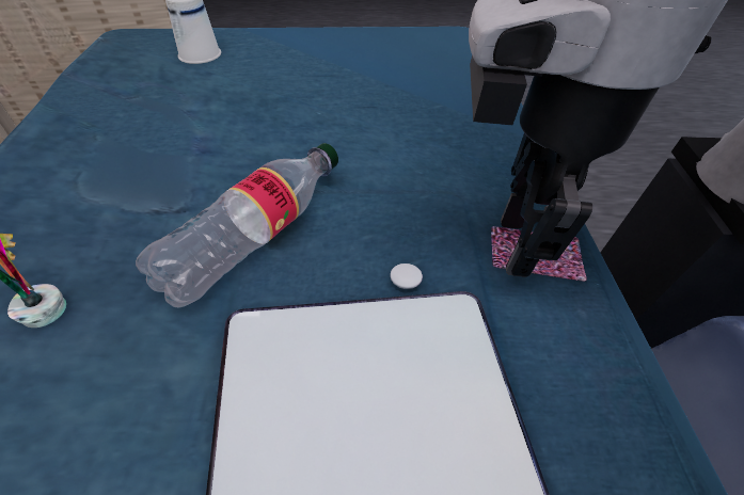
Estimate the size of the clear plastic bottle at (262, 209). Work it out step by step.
Physical size ≈ 23.0 cm
Edge pixels: (151, 288), (330, 162)
Apparent size = √((330 - 151)² + (288 - 162)²) = 219 px
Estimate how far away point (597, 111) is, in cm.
24.6
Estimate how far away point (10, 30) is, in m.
0.79
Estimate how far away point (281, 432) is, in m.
0.29
